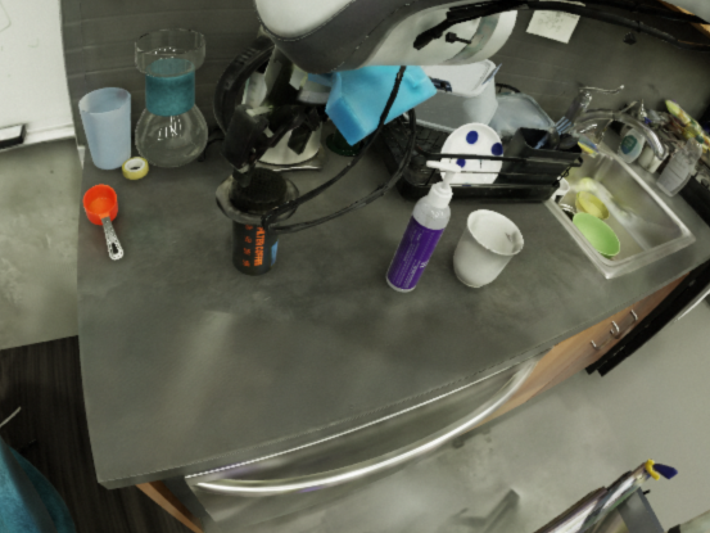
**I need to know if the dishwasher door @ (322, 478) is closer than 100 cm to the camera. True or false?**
true

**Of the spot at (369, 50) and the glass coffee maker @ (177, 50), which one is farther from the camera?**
The glass coffee maker @ (177, 50) is further.

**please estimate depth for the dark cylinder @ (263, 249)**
Looks like 55.0 cm.

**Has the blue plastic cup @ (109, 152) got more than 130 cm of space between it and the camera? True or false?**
false

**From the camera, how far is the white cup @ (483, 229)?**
Maybe 65.6 cm.

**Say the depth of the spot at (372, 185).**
It's roughly 77.2 cm from the lens.

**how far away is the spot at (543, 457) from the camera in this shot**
The spot at (543, 457) sits about 138.9 cm away.

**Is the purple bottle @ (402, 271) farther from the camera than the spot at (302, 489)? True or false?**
true

